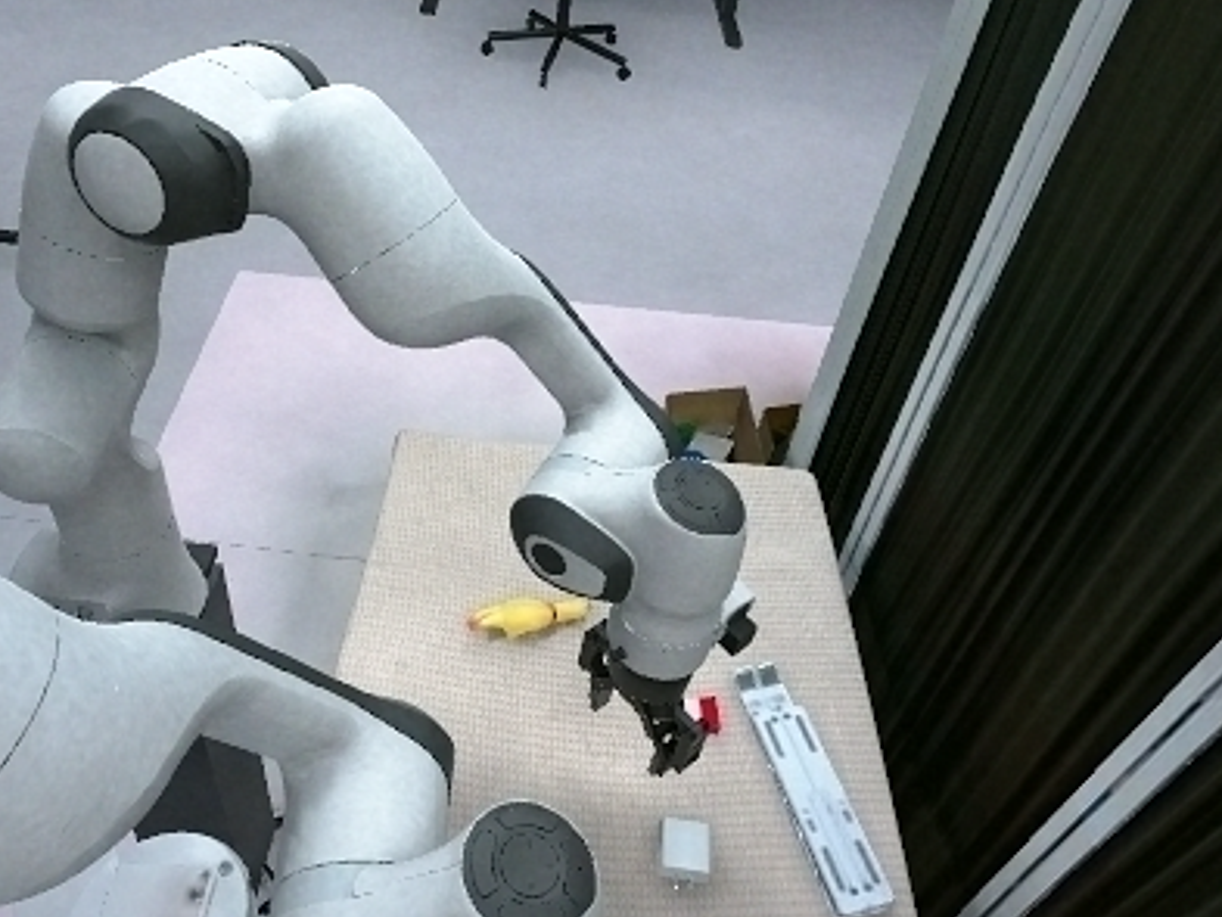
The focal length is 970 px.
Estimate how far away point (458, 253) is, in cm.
66.2
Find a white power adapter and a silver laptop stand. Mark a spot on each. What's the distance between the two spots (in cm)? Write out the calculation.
White power adapter: pixel (679, 847), depth ≈ 94.9 cm
Silver laptop stand: pixel (825, 822), depth ≈ 99.0 cm
Offset in the image plane ≈ 15.5 cm
Depth offset = 99.0 - 94.9 = 4.1 cm
Straight-line distance = √(offset in the image plane² + depth offset²) = √(15.5² + 4.1²) = 16.0 cm
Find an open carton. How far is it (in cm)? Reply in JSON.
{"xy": [698, 405], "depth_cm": 218.2}
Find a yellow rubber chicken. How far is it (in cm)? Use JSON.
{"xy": [511, 623], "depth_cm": 112.3}
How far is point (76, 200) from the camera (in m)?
0.708
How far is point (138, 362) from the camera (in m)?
0.896
